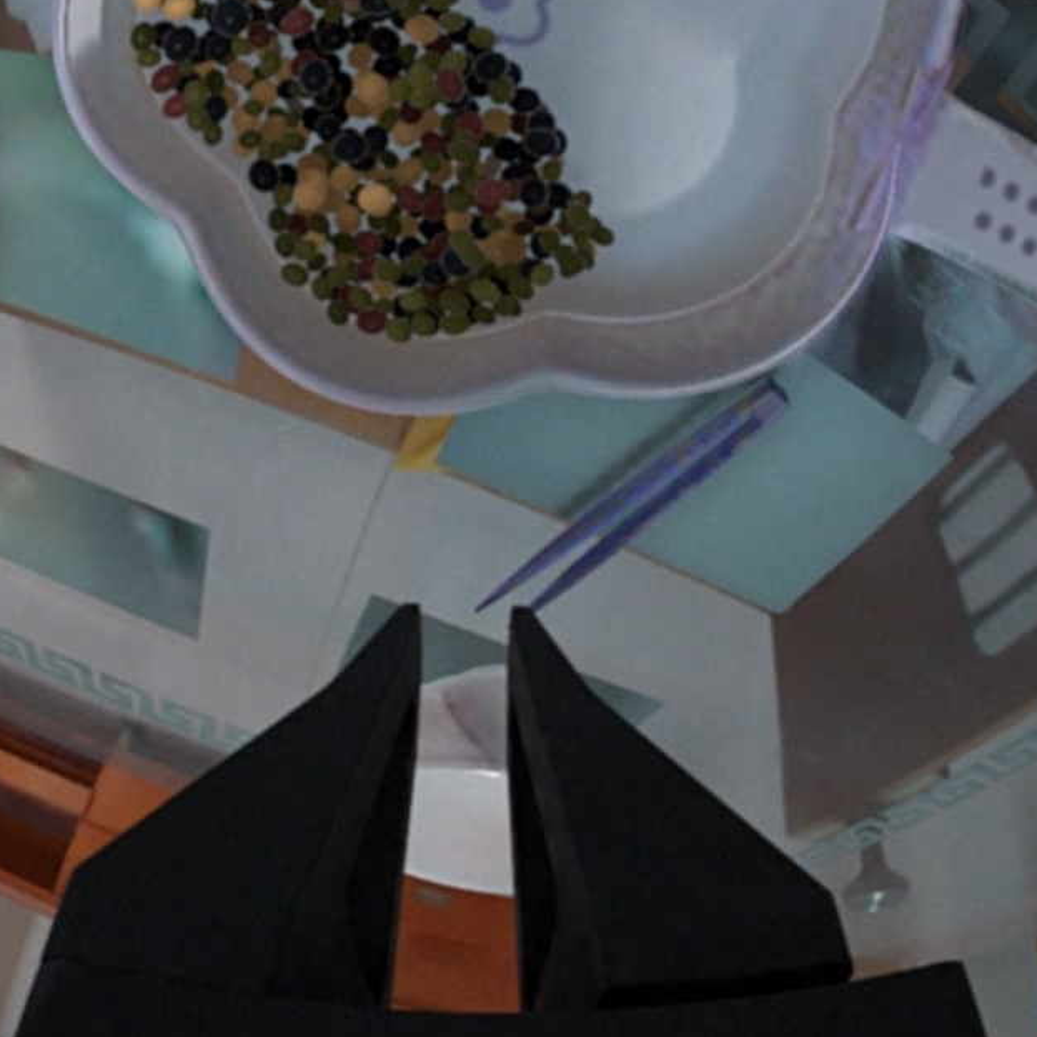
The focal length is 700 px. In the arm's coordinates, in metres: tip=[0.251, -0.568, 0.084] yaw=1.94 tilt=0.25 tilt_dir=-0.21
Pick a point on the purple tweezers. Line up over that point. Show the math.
Purple tweezers: at (618, 501)
Where the gripper would land: (516, 393)
Gap right in the picture ≈ 0.029 m
Gap up in the picture ≈ -0.024 m
Picture right, in the arm's axes = (cos(yaw), sin(yaw)) = (cos(1.94), sin(1.94)) = (-0.361, 0.933)
Picture up, in the arm's axes = (-sin(yaw), cos(yaw)) = (-0.933, -0.361)
Move = gap right × picture right + gap up × picture up = 0.029 × (-0.361, 0.933) + (-0.024) × (-0.933, -0.361) = (0.012, 0.036) m
Goal = tip + move = (0.251, -0.568) + (0.012, 0.036) = (0.263, -0.532) m
Length of the move = √(0.012² + 0.036²) = 0.038 m
Lined up already (within 0.02 m)? 0.038 ≥ 0.02, so no
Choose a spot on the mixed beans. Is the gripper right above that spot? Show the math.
Mixed beans: at (490, 72)
Where the gripper would land: (516, 393)
Gap right in the picture ≈ -0.006 m
Gap up in the picture ≈ 0.078 m
Picture right, in the arm's axes = (cos(yaw), sin(yaw)) = (cos(1.94), sin(1.94)) = (-0.361, 0.933)
Picture up, in the arm's axes = (-sin(yaw), cos(yaw)) = (-0.933, -0.361)
Move = gap right × picture right + gap up × picture up = -0.006 × (-0.361, 0.933) + 0.078 × (-0.933, -0.361) = (-0.071, -0.034) m
Goal = tip + move = (0.251, -0.568) + (-0.071, -0.034) = (0.180, -0.602) m
Length of the move = √((-0.071)² + (-0.034)²) = 0.079 m
Lined up (within 0.02 m)? 0.079 ≥ 0.02, so no
